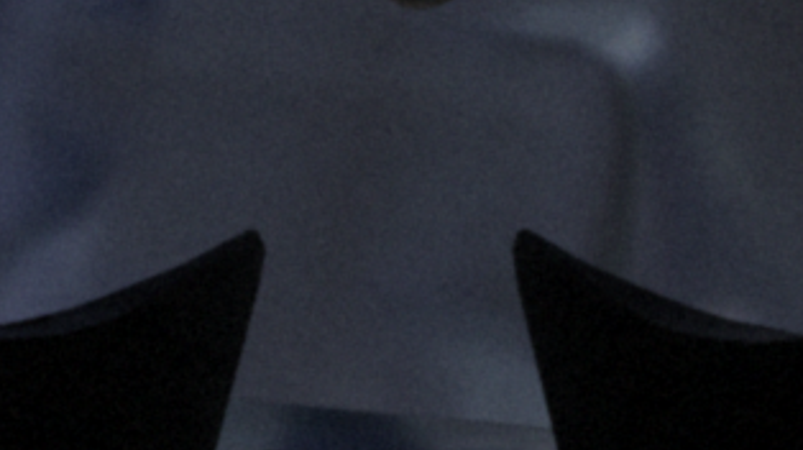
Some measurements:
### Ignoring left-right and up-down, how far ahead of the fingers along the gripper's axis is the spot at 484,72 in centimetres?
16.6 centimeters

### Left or right: which way must the jaws travel to line up with the spot at 484,72?
Right

